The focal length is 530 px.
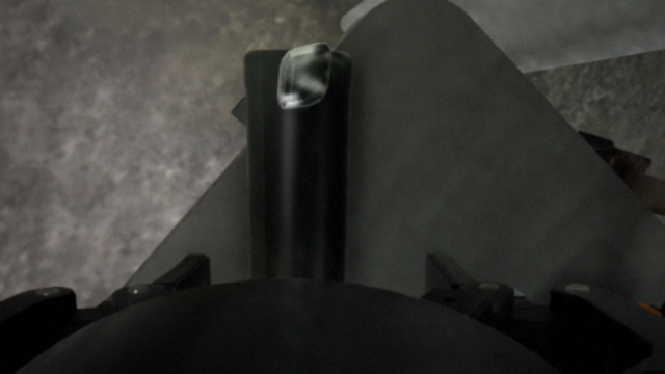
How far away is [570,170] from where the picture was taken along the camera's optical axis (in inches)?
9.68

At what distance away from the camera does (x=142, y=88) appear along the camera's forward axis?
1114mm

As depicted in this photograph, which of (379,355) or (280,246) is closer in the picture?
(379,355)

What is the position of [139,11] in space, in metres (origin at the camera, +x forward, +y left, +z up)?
(1.081, 0.397, 0.360)

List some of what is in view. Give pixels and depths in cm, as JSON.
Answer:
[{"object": "black cylinder", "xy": [286, 104], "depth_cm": 16.4}]

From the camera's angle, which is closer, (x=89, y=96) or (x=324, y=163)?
(x=324, y=163)

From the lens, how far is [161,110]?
1.130 metres

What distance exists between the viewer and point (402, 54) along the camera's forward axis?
0.223 m

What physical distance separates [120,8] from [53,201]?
433 millimetres

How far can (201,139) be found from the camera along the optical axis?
3.791 feet

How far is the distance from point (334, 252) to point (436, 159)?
7.0 cm

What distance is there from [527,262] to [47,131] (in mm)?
1108

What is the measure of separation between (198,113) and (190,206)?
209mm

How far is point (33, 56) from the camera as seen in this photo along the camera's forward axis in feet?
3.506

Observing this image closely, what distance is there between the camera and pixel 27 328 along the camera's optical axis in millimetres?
107

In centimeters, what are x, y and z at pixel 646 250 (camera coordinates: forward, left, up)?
(26.1, -15.6, -3.2)

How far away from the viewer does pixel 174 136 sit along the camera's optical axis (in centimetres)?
114.5

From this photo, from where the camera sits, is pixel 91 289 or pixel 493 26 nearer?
pixel 493 26
